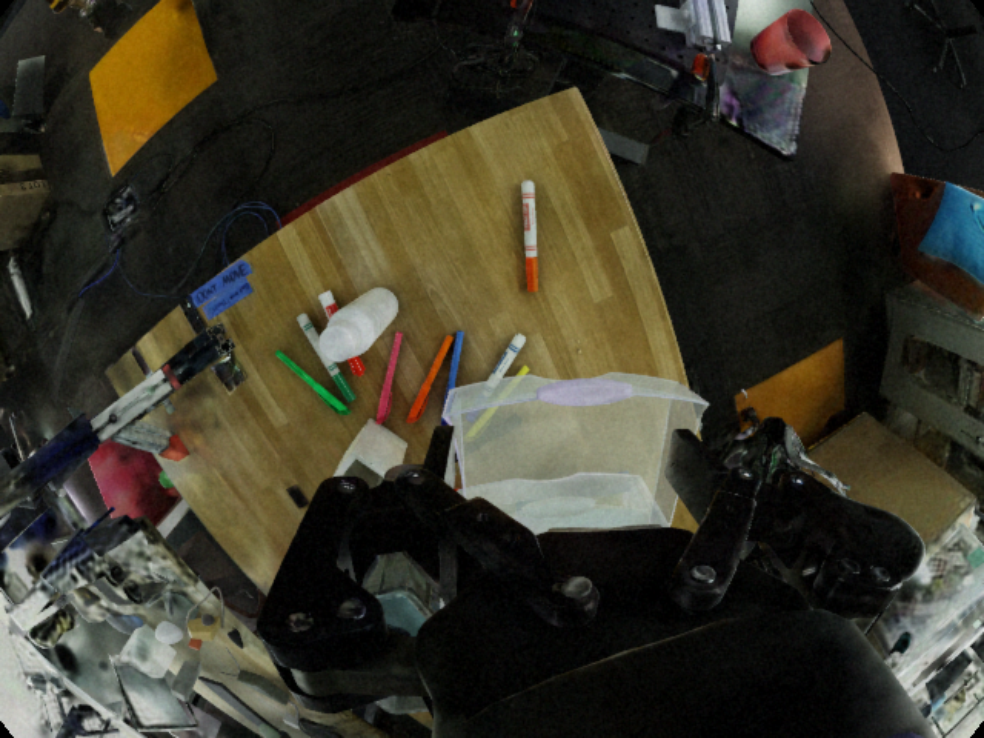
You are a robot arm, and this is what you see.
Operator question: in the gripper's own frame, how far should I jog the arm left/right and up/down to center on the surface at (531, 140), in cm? The in-plane displacement from the gripper axis to the surface at (531, 140) amounts to 1.5 cm to the right and 21.4 cm up.
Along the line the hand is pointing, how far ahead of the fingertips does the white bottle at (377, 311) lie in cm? Something like 26.6 cm.
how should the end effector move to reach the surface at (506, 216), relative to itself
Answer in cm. The fingertips need to go 1.5 cm to the left, 11.6 cm up and 36.7 cm forward.
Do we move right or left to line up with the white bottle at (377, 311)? Hmm, left.
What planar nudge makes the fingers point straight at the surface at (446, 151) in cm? 8.8 cm to the left and 19.9 cm up, then it's aligned.
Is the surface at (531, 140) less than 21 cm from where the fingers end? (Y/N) N
